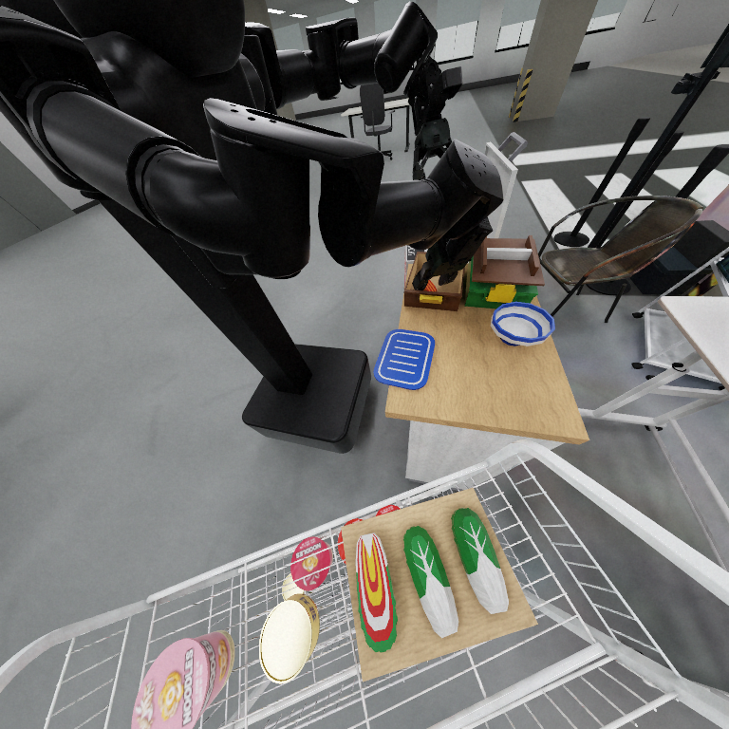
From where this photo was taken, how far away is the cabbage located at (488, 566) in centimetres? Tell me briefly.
Roughly 31.5 cm.

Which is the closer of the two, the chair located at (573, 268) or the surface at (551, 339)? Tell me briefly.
That's the surface at (551, 339).

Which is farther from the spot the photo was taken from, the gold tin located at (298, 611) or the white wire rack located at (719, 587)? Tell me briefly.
The more distant is the gold tin.

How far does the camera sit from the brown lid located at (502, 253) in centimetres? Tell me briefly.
I'd estimate 55.7 cm.

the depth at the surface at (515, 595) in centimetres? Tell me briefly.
It's 31.8 cm away.

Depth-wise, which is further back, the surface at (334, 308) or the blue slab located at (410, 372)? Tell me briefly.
The surface at (334, 308) is the more distant one.

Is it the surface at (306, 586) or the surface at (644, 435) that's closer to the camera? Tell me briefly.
That would be the surface at (306, 586).

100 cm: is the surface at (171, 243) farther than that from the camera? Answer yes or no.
No.

